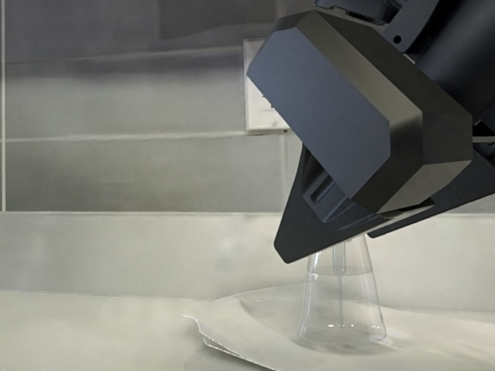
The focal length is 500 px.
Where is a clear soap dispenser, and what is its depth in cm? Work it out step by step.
Pixel: (343, 271)
Opposite edges: (302, 302), (376, 286)
Size in pixels = √((376 − 302)² + (302 − 286)²) = 76 px
Real size ≈ 6.9 cm
Depth = focal length × real size / size in pixels = 500 × 6.9 / 76 = 45.4 cm
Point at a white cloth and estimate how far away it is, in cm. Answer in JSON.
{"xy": [449, 367], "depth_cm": 38.3}
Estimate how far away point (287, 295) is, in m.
0.566
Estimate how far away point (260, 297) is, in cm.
56.8
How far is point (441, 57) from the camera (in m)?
0.176
